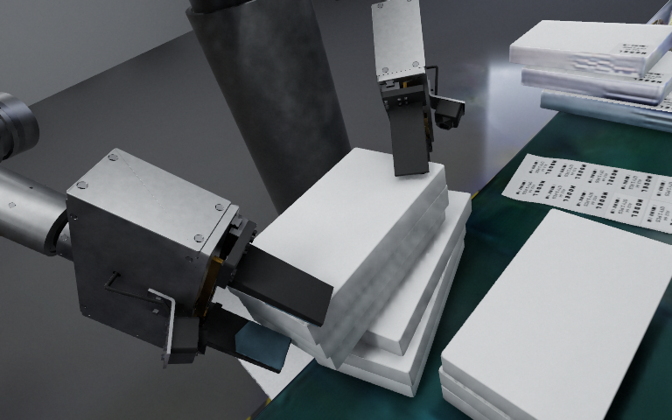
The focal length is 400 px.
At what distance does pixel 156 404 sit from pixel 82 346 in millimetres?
486

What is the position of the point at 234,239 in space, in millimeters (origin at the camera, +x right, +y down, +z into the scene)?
(-62, 18, 243)

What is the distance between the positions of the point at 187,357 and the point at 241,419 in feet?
3.460

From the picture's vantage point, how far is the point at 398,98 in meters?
0.354

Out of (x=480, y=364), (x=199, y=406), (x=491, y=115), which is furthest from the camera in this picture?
(x=491, y=115)

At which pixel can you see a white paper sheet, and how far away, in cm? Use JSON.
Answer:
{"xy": [557, 188], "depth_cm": 51.5}

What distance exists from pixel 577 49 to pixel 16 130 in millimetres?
698

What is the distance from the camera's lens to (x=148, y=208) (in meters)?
0.224

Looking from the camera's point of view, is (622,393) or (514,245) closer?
(622,393)

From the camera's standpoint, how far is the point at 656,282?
31.2cm

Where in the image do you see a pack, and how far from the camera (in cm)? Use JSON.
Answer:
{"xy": [630, 55], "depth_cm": 54.4}

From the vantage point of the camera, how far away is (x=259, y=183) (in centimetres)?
207.4

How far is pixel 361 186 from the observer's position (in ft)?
1.212

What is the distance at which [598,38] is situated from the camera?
23.67 inches

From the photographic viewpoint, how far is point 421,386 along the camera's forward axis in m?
0.373

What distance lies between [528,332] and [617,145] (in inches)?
15.32

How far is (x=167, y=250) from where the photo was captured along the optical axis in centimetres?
22.5

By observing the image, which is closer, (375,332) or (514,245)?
(375,332)

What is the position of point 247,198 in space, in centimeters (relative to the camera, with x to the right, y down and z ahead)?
(-44.7, -5.9, 199.9)
